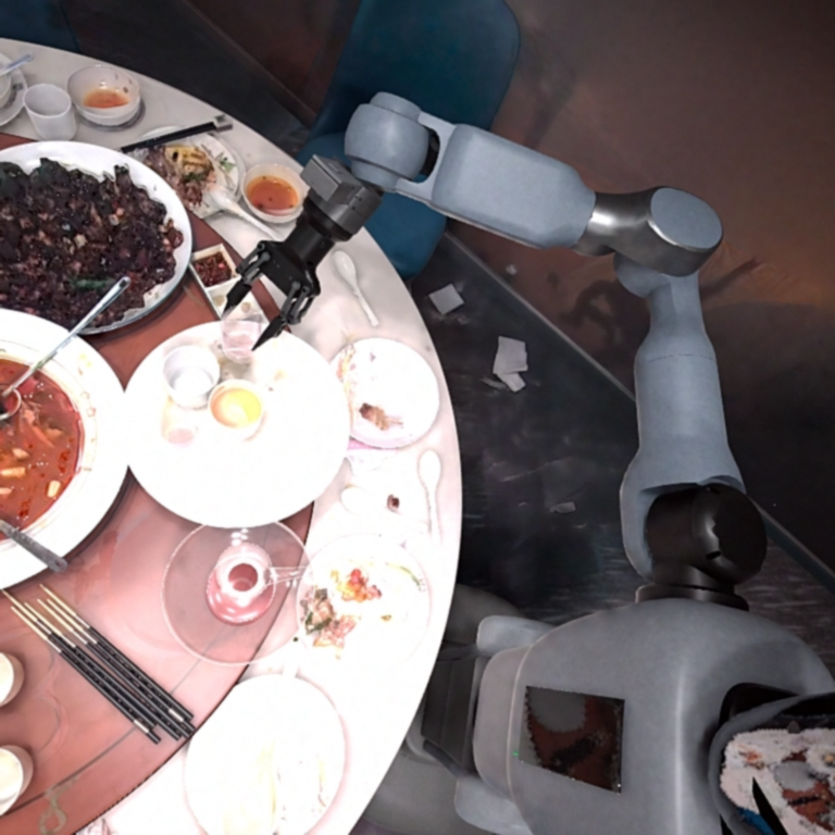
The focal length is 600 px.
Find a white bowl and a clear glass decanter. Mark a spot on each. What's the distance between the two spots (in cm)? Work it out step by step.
White bowl: pixel (119, 103), depth ≈ 112.8 cm
Clear glass decanter: pixel (223, 580), depth ≈ 66.2 cm
Offset in the image plane ≈ 84.2 cm
Depth offset = 112.8 - 66.2 = 46.6 cm
Distance = sqrt(offset in the image plane^2 + depth offset^2) = sqrt(84.2^2 + 46.6^2) = 96.2 cm
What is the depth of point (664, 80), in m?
1.378
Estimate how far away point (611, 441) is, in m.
2.132
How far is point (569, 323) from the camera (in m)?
2.092
